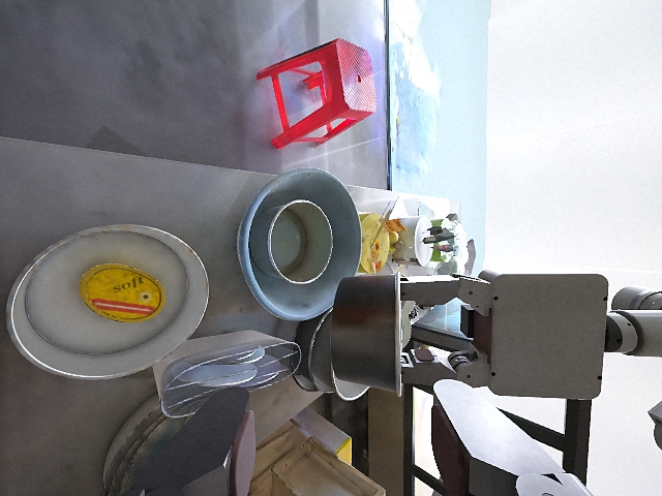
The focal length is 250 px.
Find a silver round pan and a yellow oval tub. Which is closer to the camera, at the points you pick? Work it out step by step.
Silver round pan: at (367, 305), depth ≈ 28.2 cm
Yellow oval tub: at (122, 289), depth ≈ 33.0 cm
Depths: 28.2 < 33.0
Closer to the camera: silver round pan
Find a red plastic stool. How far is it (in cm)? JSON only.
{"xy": [355, 107], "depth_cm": 108.7}
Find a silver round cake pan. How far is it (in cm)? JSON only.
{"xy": [43, 360], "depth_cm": 26.9}
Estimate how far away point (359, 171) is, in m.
1.921
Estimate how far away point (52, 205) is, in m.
0.311
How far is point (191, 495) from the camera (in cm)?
8.4
